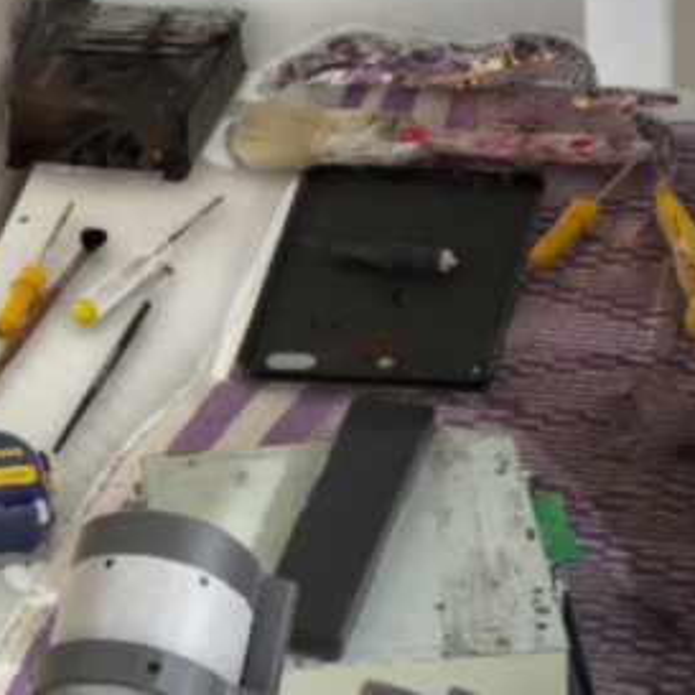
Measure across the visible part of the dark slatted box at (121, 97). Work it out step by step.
Actual size ≈ 11.3 cm
Opposite edges: (12, 89), (226, 105)
Size in the image = √((226 - 12)² + (105 - 89)²) = 215 px
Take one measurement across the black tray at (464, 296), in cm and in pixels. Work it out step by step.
Actual size ≈ 12.1 cm
Opposite edges: (267, 270), (519, 284)
Size in the image = √((519 - 267)² + (284 - 270)²) = 252 px
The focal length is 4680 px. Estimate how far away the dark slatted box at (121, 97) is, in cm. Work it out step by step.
Distance = focal length · actual size / size in the image = 4680 · 11.3 / 215 = 246.0 cm
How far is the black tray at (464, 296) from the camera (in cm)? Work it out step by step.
Distance = focal length · actual size / size in the image = 4680 · 12.1 / 252 = 224.7 cm
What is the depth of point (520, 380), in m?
2.169
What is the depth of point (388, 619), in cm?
192.1
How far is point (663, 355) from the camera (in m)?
2.178
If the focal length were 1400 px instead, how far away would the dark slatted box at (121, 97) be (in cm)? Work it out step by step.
Distance = focal length · actual size / size in the image = 1400 · 11.3 / 215 = 73.6 cm
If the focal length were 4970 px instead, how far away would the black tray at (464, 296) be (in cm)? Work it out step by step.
Distance = focal length · actual size / size in the image = 4970 · 12.1 / 252 = 238.6 cm
